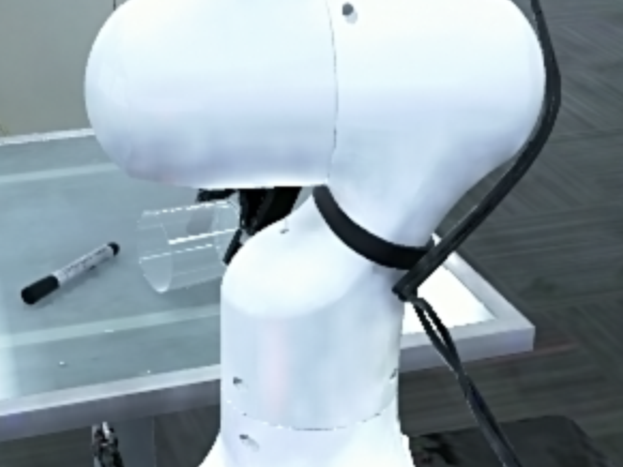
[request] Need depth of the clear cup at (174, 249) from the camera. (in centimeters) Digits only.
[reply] 130.2
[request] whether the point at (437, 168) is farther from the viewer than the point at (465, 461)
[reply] No.
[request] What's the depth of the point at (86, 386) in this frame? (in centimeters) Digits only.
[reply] 118.0
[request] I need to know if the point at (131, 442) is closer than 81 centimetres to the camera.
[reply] No.
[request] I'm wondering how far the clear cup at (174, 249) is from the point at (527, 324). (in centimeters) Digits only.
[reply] 34.1
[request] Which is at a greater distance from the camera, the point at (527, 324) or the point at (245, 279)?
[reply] point at (527, 324)
